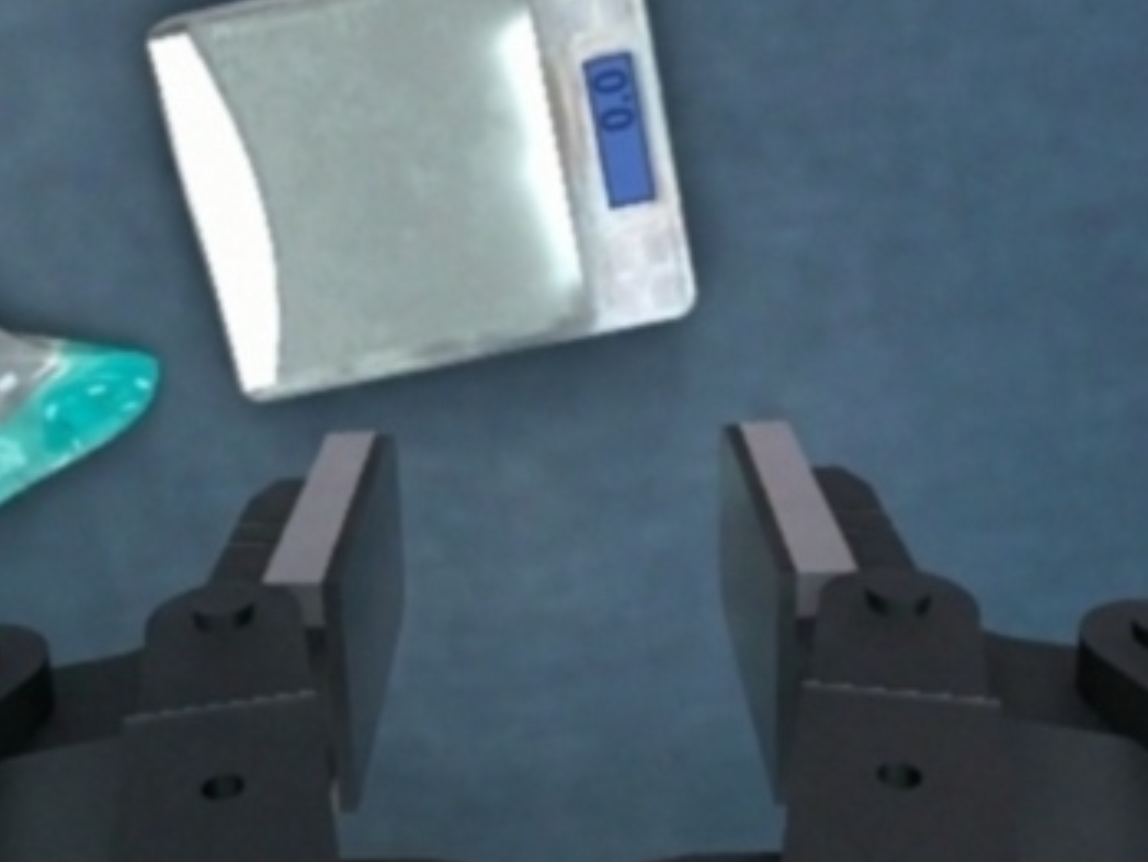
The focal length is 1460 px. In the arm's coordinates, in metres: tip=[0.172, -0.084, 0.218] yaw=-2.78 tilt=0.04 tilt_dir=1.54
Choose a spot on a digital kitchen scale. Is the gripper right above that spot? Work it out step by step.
Digital kitchen scale: pixel (327, 103)
Going straight down, the gripper lands at: (567, 111)
Offset right in the image: about -0.061 m
Offset up in the image: about 0.004 m
Image right, in the arm's axes = (cos(yaw), sin(yaw)) = (cos(-2.78), sin(-2.78)) = (-0.935, -0.354)
Image up, in the arm's axes = (-sin(yaw), cos(yaw)) = (0.354, -0.935)
Move = offset right * image right + offset up * image up = -0.061 * (-0.935, -0.354) + 0.004 * (0.354, -0.935) = (0.058, 0.018) m
Goal = tip + move = (0.172, -0.084) + (0.058, 0.018) = (0.230, -0.066) m
Distance to move = sqrt(0.058^2 + 0.018^2) = 0.061 m
Lined up (within 0.02 m)? 0.061 >= 0.02, so no
